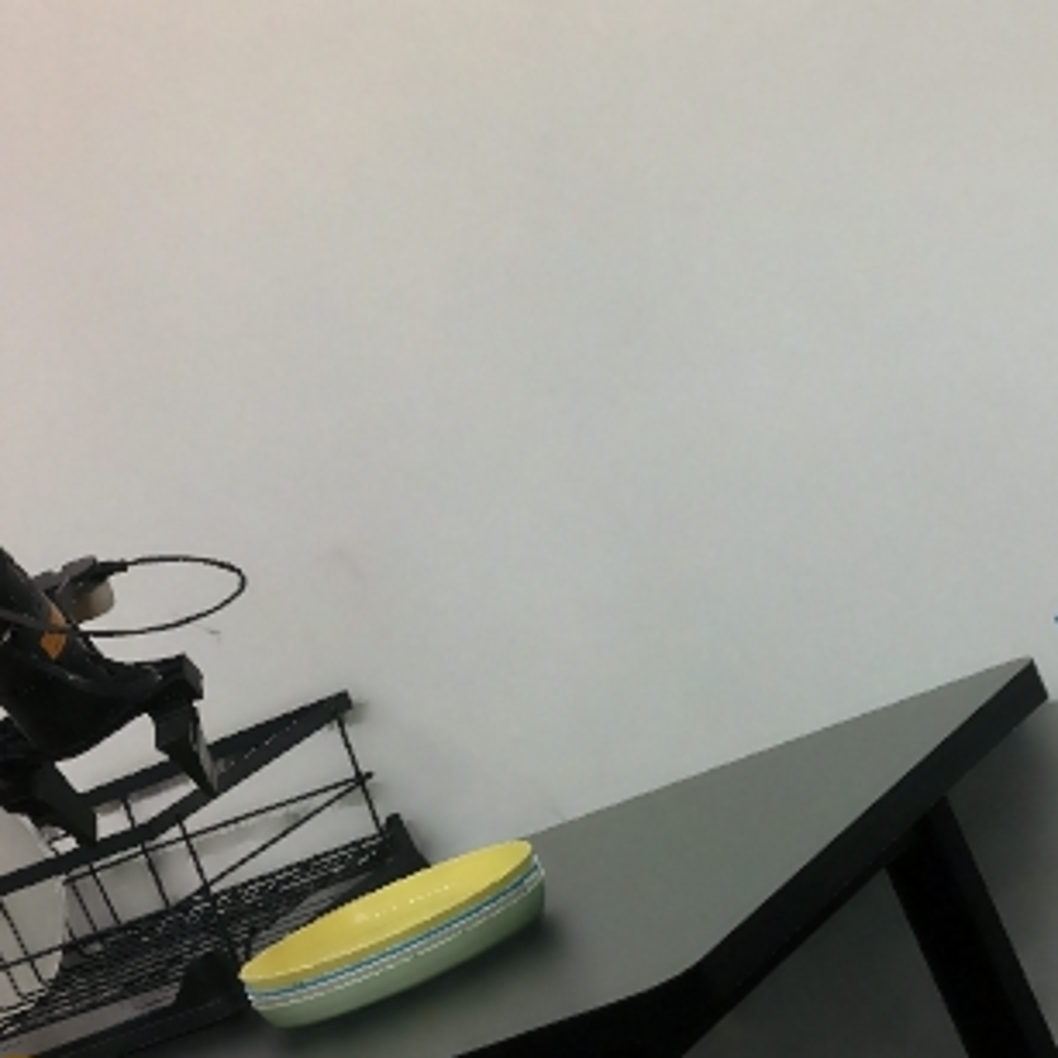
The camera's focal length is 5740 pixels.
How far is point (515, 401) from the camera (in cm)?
356.7
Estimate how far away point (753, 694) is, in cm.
357.0
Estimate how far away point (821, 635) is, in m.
3.541
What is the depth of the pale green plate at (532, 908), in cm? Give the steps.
Physical size ≈ 17.0 cm
Edge pixels: (272, 1026), (543, 900)
Apparent size = √((543 − 272)² + (1026 − 900)²) = 299 px
Depth = focal length × physical size / apparent size = 5740 × 17.0 / 299 = 326.4 cm
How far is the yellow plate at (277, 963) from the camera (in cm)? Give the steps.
Physical size ≈ 18.9 cm
Edge pixels: (248, 987), (530, 846)
Apparent size = √((530 − 248)² + (987 − 846)²) = 315 px
Depth = focal length × physical size / apparent size = 5740 × 18.9 / 315 = 344.4 cm
